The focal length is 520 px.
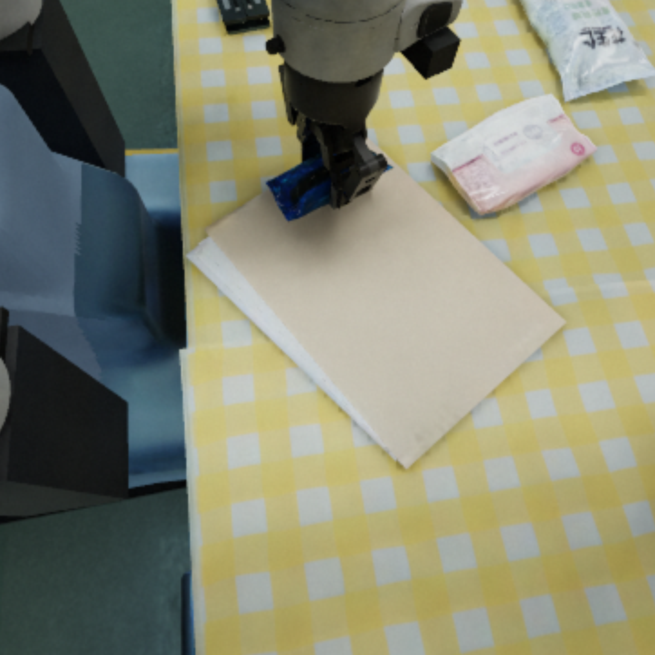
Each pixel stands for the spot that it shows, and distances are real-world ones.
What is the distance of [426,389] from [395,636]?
0.194 metres

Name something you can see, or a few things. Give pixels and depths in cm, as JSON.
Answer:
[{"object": "black laptop stand", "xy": [237, 15], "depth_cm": 61.1}, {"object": "white snack bag", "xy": [576, 49], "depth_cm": 60.1}, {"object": "small blue packet", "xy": [303, 199], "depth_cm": 48.7}]

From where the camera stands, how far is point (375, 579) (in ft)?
1.397

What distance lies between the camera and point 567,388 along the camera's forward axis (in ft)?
1.601

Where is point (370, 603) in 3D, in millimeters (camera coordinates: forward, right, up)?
(420, 34, -215)

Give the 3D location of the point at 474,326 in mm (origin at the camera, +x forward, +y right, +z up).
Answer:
(497, 142, 3)

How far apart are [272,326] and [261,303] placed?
0.086ft

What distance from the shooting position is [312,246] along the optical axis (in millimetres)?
519

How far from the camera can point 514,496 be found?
0.452m

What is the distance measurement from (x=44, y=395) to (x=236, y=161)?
0.312 m

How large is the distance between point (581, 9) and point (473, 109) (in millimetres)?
189

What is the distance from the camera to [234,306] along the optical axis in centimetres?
50.1

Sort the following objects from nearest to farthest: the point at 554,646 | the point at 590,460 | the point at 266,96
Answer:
1. the point at 554,646
2. the point at 590,460
3. the point at 266,96

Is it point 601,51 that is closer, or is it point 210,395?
point 210,395

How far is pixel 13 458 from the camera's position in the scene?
1.492ft

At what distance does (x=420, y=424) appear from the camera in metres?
0.462

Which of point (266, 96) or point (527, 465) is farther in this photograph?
point (266, 96)

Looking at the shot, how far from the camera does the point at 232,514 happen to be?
437 mm
